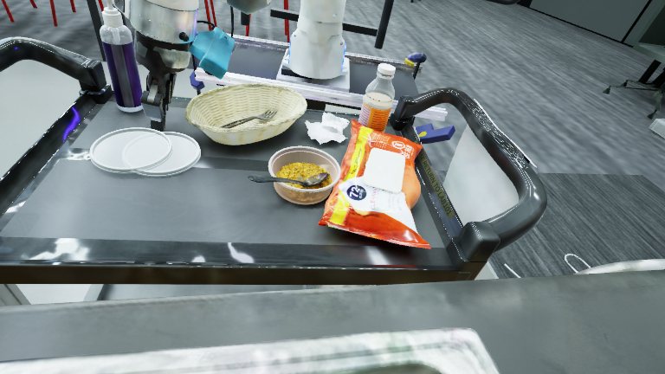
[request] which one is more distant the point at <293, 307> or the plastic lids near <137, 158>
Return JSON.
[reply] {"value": "plastic lids near <137, 158>"}
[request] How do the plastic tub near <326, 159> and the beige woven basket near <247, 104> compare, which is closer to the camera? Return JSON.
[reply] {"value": "plastic tub"}
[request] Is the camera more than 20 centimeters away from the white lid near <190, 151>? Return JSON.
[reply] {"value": true}
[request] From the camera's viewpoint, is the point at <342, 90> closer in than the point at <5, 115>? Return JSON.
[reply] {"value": true}
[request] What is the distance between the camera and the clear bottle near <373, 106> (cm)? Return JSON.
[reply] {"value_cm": 68.8}
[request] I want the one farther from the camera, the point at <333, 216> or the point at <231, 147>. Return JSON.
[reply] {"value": "point at <231, 147>"}
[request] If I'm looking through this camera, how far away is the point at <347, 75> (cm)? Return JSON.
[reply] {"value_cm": 100.1}
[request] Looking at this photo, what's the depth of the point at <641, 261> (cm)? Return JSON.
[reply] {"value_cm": 63.3}
